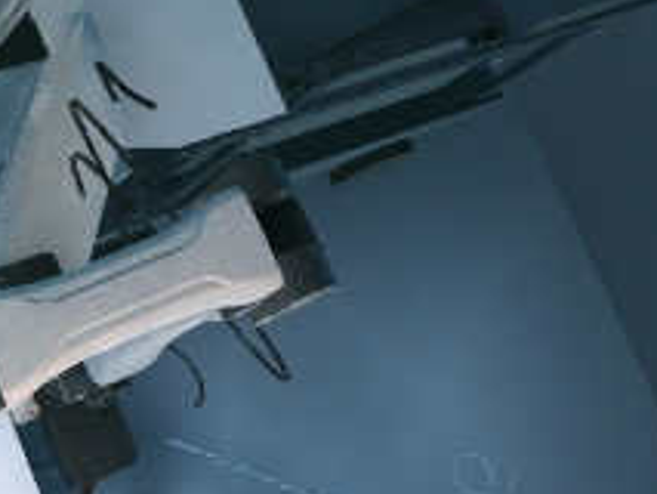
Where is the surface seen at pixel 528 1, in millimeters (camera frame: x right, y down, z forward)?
(214, -263, 1645)

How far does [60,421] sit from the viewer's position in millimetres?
1256

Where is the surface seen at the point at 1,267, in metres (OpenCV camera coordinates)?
(-0.280, 0.017, 1.268)

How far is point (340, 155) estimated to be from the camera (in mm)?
2141

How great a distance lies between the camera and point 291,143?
2086mm

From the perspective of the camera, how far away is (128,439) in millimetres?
1282

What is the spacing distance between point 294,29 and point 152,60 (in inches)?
7.60

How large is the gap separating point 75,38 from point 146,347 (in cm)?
42.0

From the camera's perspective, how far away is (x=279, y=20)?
1552mm

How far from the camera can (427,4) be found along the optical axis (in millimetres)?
1658

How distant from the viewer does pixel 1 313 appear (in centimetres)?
81.9

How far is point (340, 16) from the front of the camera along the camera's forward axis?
1593 millimetres

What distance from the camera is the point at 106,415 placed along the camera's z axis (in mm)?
1283

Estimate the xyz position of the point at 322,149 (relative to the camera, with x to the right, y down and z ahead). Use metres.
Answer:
(-0.009, -0.136, 2.109)
